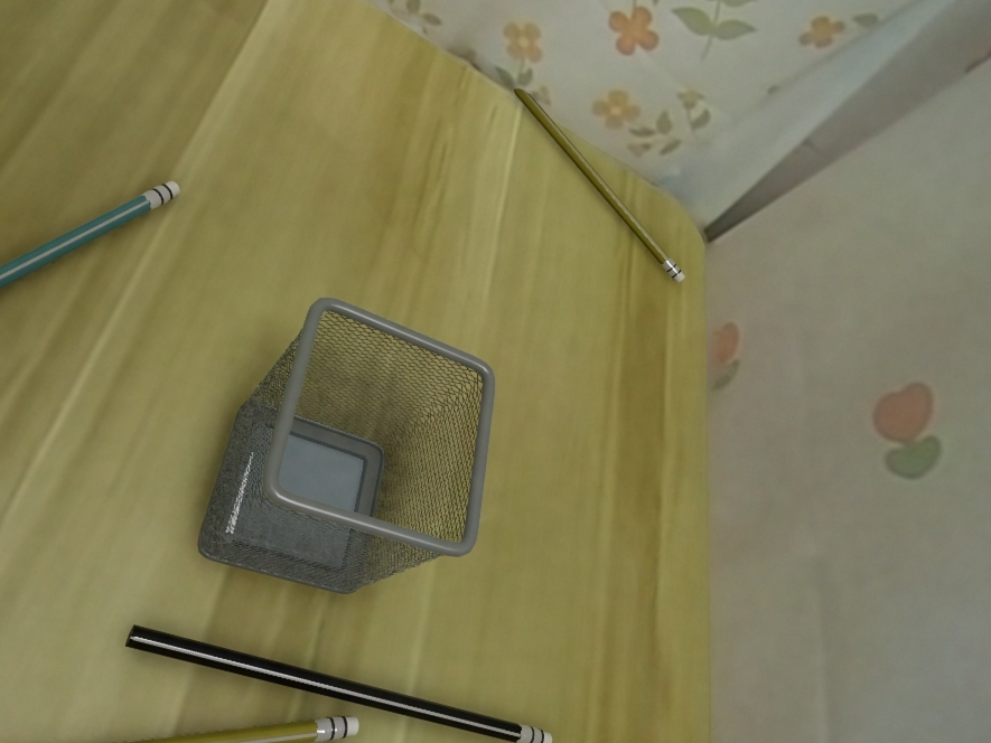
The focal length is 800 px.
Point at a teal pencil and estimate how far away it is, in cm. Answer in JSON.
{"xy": [33, 259], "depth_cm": 31.5}
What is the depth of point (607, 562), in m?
0.420
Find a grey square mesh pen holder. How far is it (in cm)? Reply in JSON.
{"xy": [291, 464], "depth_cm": 34.3}
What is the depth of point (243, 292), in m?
0.368
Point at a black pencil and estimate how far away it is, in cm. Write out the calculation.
Pixel: (375, 699)
Edges: (129, 635), (551, 740)
Span in pixels = sqrt((551 - 129)^2 + (740 - 635)^2) = 435 px
Real span ≈ 18.1 cm
Depth = focal length * real span / span in pixels = 800 * 18.1 / 435 = 33.3 cm
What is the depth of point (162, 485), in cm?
31.4
